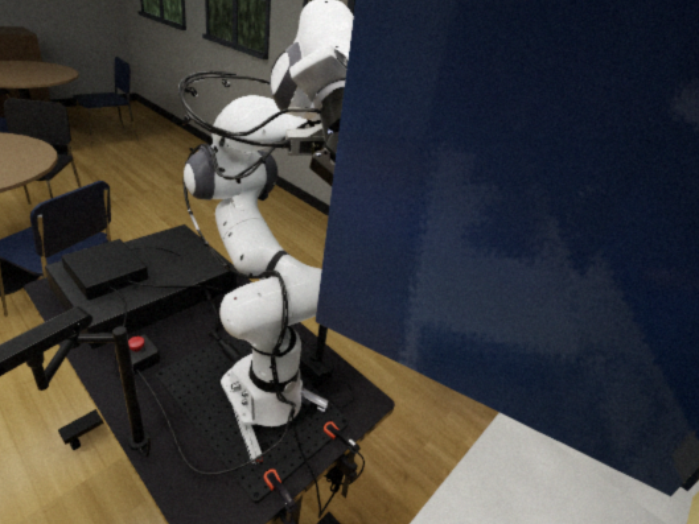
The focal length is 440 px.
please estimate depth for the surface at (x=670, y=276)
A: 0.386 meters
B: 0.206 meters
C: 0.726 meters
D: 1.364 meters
A
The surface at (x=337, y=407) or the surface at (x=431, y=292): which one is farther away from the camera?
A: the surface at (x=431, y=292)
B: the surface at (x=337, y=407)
B
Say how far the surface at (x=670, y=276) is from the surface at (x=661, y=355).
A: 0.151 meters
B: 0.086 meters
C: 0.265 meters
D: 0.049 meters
B
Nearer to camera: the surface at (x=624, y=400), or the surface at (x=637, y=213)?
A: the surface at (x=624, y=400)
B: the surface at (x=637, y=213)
B
